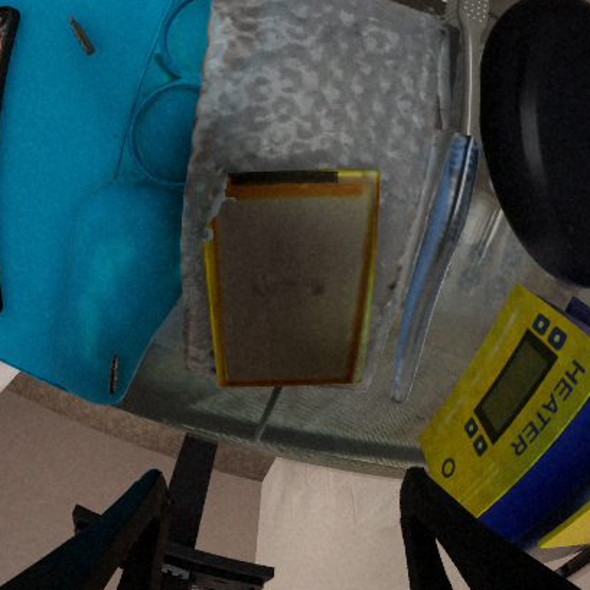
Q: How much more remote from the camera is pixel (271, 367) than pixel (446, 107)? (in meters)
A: approx. 0.033 m
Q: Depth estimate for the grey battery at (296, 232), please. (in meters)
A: approx. 0.117 m
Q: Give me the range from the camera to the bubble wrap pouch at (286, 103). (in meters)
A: approx. 0.100 m
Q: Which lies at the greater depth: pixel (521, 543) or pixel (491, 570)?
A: pixel (521, 543)
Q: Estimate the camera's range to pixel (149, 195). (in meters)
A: approx. 0.112 m
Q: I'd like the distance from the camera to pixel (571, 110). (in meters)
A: approx. 0.086 m
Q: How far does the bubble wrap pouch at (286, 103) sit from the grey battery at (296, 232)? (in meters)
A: approx. 0.046 m
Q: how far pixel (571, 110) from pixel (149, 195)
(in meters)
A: approx. 0.170 m
